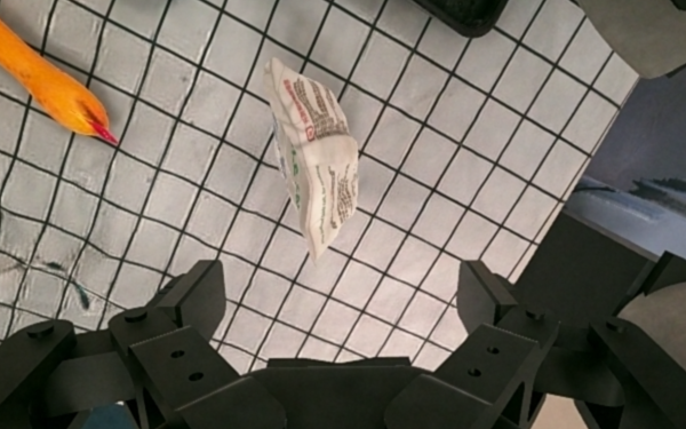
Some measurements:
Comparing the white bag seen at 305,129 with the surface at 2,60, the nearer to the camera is the white bag seen at 305,129.
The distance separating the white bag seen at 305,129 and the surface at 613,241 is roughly 16.1 in.
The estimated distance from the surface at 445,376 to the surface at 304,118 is 7.2 in.
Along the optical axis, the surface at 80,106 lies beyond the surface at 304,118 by 3.9 in.
